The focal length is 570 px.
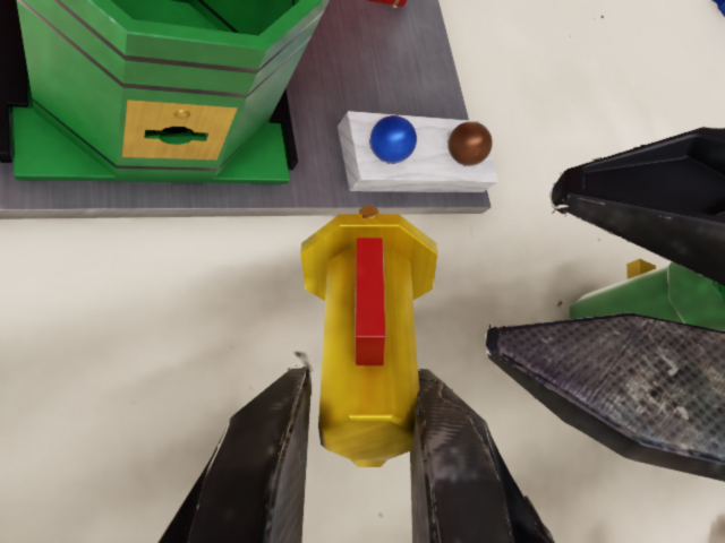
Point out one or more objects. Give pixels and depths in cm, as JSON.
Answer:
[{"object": "brown marble", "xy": [470, 147], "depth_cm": 18.8}, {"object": "tap", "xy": [378, 335], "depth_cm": 7.4}, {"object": "blue marble", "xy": [390, 135], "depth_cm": 17.4}]

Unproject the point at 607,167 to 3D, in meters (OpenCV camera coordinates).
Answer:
(0.032, -0.013, 0.074)

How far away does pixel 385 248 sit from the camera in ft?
0.305

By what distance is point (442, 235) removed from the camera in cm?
20.3

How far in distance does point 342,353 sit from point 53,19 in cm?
8.9

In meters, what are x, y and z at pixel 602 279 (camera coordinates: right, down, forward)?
(0.096, 0.003, 0.229)

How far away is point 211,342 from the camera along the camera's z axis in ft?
0.520

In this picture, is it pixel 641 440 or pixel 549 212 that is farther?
pixel 549 212

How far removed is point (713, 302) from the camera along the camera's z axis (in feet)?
0.531

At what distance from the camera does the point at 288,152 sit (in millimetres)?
174

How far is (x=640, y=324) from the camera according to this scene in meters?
0.112

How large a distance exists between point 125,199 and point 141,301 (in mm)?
28

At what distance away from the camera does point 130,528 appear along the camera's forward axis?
13.7cm

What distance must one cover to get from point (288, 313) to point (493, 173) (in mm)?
88

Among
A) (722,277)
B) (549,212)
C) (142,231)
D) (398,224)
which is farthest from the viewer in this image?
(549,212)

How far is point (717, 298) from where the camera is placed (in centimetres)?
16.0

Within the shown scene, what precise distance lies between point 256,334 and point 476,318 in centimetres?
7.8

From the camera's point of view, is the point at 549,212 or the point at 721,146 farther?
the point at 549,212
